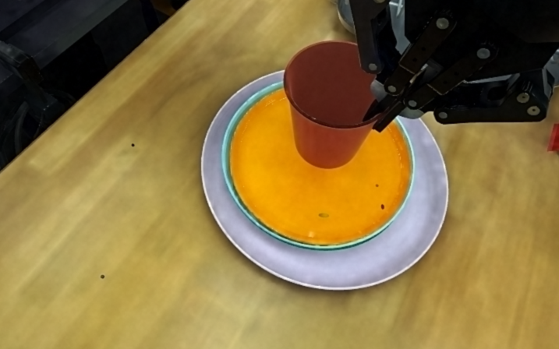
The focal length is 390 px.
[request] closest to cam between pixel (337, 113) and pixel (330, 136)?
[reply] pixel (330, 136)
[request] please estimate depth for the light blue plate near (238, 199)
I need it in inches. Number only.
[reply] 13.9
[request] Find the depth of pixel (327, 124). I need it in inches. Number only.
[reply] 10.2
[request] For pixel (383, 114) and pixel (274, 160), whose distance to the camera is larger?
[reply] pixel (274, 160)
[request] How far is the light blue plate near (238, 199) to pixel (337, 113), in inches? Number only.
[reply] 4.7
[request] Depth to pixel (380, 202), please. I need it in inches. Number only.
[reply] 14.4
